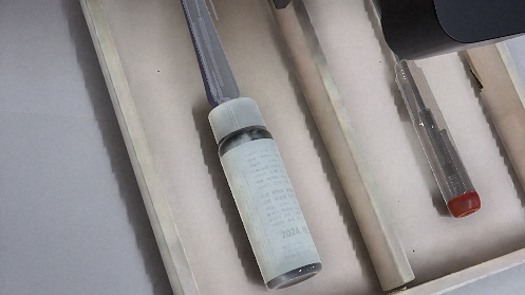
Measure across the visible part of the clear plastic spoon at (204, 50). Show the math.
True size ~ 1.3 cm
Edges: (195, 54), (222, 45)
Apparent size = sqrt((222 - 195)**2 + (54 - 45)**2) = 28 px
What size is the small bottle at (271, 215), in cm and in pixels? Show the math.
True size ~ 6.6 cm
Edges: (240, 130), (297, 284)
Apparent size = sqrt((297 - 240)**2 + (284 - 130)**2) = 164 px
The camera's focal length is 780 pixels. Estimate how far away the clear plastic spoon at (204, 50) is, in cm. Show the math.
Depth = focal length * true size / apparent size = 780 * 1.3 / 28 = 36.2 cm
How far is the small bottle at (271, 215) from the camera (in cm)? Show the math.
Depth = focal length * true size / apparent size = 780 * 6.6 / 164 = 31.4 cm
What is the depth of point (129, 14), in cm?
34.4
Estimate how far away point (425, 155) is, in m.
0.364
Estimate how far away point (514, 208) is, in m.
0.368
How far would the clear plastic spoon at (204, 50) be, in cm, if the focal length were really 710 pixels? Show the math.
Depth = focal length * true size / apparent size = 710 * 1.3 / 28 = 33.0 cm
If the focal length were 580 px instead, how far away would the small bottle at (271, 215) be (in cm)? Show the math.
Depth = focal length * true size / apparent size = 580 * 6.6 / 164 = 23.3 cm
